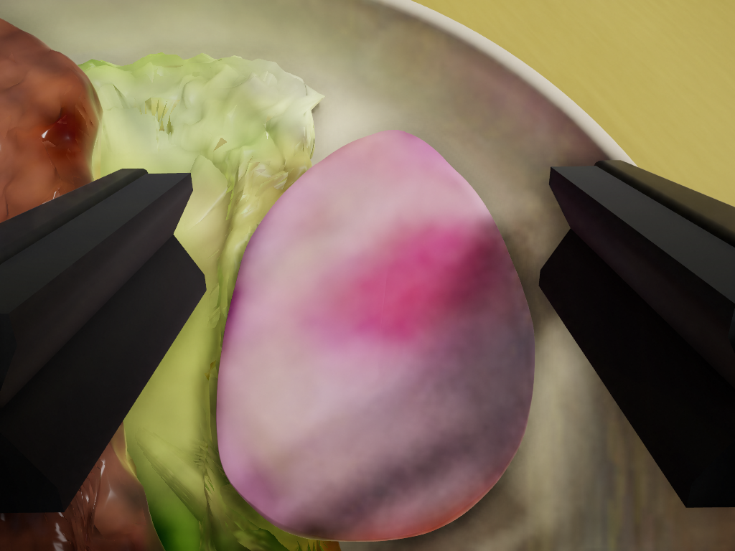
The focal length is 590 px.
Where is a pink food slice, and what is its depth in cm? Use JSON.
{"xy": [347, 415], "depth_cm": 9.8}
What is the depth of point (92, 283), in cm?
6.5
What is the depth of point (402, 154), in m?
0.12
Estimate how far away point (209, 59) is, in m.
0.14
